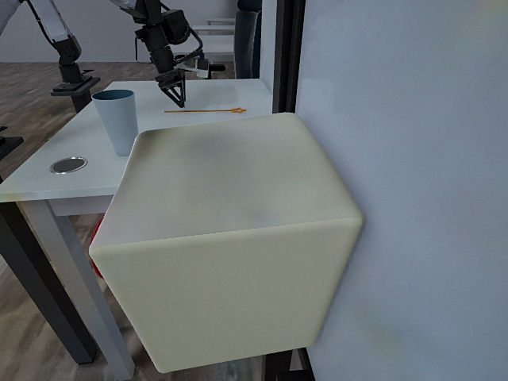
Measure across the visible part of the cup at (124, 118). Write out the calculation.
Real size ≈ 6.7 cm
Endpoints: (104, 127), (136, 114)
Apparent size = √((136 − 104)² + (127 − 114)²) = 35 px
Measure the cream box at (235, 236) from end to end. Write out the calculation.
Real size ≈ 9.6 cm
Endpoints: (92, 263), (362, 213)
Apparent size = √((362 − 92)² + (263 − 213)²) = 275 px
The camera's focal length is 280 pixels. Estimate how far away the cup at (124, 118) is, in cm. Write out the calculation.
Distance = focal length × real size / apparent size = 280 × 6.7 / 35 = 53.6 cm
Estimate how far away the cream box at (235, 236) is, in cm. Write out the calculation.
Distance = focal length × real size / apparent size = 280 × 9.6 / 275 = 9.8 cm
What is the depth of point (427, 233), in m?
0.07
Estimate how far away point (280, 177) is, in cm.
11.5
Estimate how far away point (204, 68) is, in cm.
77.3
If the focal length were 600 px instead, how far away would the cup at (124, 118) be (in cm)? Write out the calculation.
Distance = focal length × real size / apparent size = 600 × 6.7 / 35 = 114.9 cm
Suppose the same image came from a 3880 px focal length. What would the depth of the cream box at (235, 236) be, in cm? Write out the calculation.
Distance = focal length × real size / apparent size = 3880 × 9.6 / 275 = 135.4 cm
